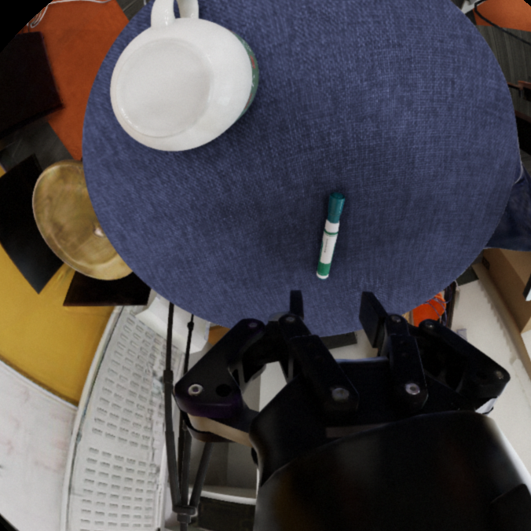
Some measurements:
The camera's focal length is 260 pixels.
### Tell me how far into the scene the marker at (x=321, y=269) sits, measured from the camera.
(A) 16.4 centimetres
(B) 35.1 centimetres
(B)

### Which way is pixel (x=88, y=106), left or right of the gripper jaws?
(A) left
(B) right
(A)

### Is pixel (x=439, y=133) on the left or right of the gripper as seen in the photo?
(A) left
(B) right
(B)

### Is the separation between pixel (x=269, y=100) and the tool tip below 8 centimetres?
(A) Yes
(B) No
(B)

### how much further does the gripper need to advance to be level with pixel (x=88, y=106)
(A) 5.5 centimetres
(B) 3.8 centimetres
(C) 7.8 centimetres
(C)

